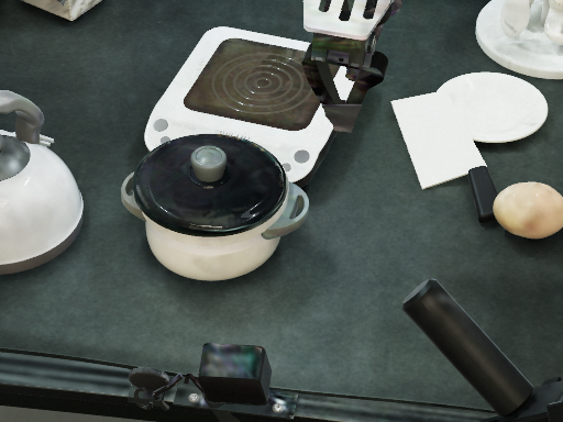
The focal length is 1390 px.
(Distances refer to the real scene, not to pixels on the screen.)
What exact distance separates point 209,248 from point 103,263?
99 millimetres

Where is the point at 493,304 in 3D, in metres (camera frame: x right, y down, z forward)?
(0.162, 0.072, 1.063)

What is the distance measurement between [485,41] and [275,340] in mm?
417

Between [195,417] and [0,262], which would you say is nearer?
[195,417]

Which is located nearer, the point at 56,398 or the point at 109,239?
the point at 56,398

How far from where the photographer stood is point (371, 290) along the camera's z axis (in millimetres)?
1075

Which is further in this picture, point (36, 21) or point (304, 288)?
point (36, 21)

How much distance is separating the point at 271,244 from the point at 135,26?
35.8 cm

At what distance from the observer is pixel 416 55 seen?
1305mm

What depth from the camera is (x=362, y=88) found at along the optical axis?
95.2 cm

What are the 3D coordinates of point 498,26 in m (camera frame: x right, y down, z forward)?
(0.205, -0.174, 1.316)

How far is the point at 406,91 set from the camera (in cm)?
126.4

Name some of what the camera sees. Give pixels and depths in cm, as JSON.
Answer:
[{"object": "black round lid", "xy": [243, 192], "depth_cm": 104.9}, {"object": "potato", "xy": [525, 209], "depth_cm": 108.6}, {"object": "white kettle", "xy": [35, 225], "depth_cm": 107.7}, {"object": "white plate", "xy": [498, 108], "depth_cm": 123.9}]

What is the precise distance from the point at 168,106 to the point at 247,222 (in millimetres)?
202

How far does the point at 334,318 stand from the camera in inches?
41.49

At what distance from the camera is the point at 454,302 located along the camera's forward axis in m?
0.73

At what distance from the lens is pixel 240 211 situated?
1.04 m

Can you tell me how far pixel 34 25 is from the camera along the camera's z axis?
1.35 m
